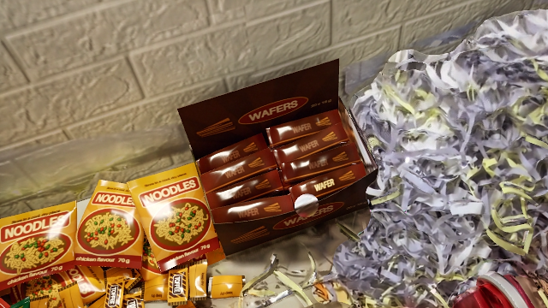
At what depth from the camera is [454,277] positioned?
0.648 metres

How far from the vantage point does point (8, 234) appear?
67.8 centimetres

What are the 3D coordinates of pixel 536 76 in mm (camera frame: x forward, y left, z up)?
(702, -347, 102)

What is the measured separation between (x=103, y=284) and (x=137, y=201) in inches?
4.90

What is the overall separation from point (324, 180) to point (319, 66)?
149 millimetres

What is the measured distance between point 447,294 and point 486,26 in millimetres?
374

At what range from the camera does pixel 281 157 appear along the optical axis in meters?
0.714

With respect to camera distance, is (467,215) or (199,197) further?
(199,197)

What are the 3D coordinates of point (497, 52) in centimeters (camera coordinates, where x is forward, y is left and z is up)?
(71.9, -30.3, 13.7)

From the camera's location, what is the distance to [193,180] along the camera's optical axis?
72.0 cm

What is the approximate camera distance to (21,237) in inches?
26.62

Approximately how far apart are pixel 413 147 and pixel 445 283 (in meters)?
0.172

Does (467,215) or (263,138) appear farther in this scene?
(263,138)

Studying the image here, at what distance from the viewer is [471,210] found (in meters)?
0.624

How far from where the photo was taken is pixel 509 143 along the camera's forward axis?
0.661 metres

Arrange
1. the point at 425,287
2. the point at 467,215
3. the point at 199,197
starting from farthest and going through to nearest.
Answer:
the point at 199,197 > the point at 425,287 > the point at 467,215

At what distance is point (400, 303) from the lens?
2.169 ft
